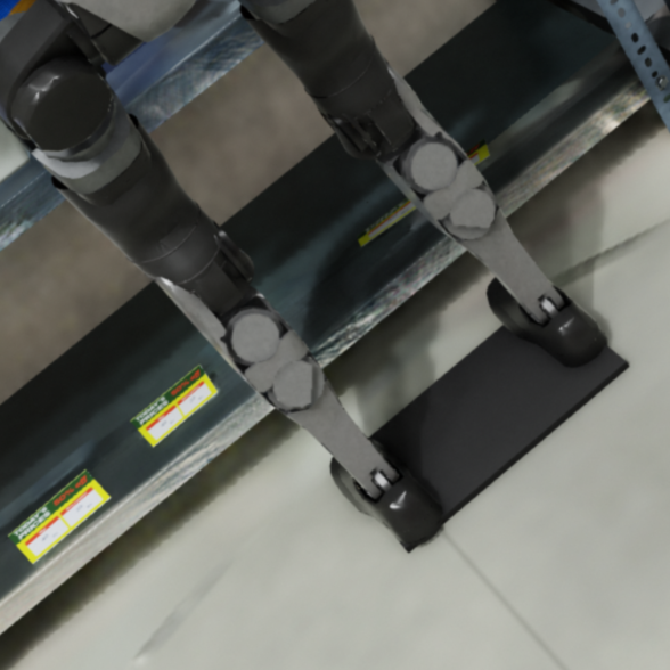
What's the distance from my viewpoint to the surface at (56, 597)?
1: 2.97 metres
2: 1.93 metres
2
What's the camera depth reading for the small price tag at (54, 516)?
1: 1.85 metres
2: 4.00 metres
1
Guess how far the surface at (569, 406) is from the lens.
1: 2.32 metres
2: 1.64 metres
2
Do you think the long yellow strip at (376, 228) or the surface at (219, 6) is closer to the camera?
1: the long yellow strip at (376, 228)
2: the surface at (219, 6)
2
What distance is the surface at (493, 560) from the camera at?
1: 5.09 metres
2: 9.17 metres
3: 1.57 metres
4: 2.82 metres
3
